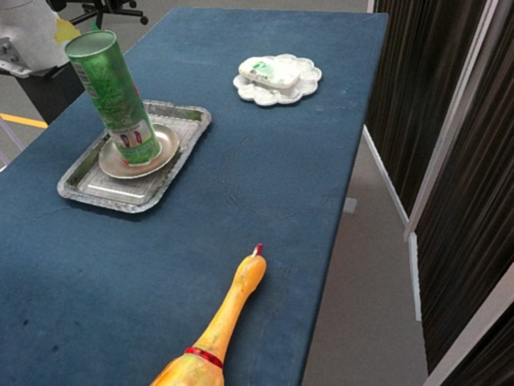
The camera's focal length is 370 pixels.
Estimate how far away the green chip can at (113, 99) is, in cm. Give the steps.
Real size ≈ 6.7 cm
Endpoints: (95, 109), (136, 87)
Apparent size = √((136 - 95)² + (109 - 87)²) = 47 px
Depth = focal length · real size / apparent size = 370 · 6.7 / 47 = 52.7 cm
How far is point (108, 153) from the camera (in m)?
0.645
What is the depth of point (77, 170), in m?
0.616
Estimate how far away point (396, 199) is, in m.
1.306
